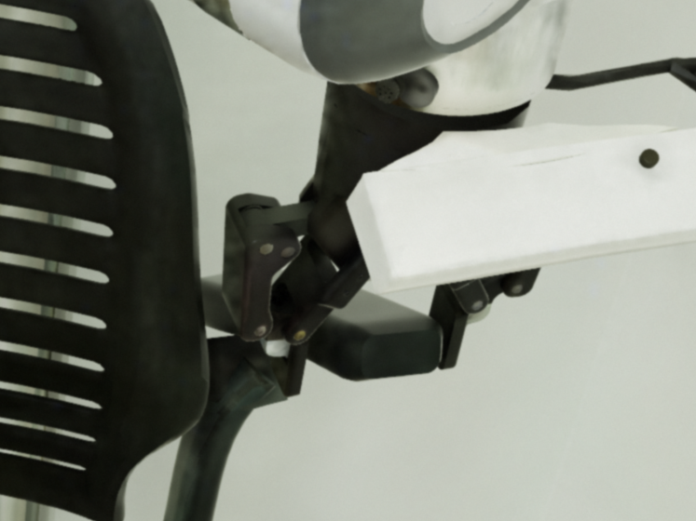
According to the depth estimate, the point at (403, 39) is 40.8 centimeters from the camera.
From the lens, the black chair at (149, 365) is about 77.9 centimeters away.
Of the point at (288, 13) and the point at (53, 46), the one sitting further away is the point at (53, 46).
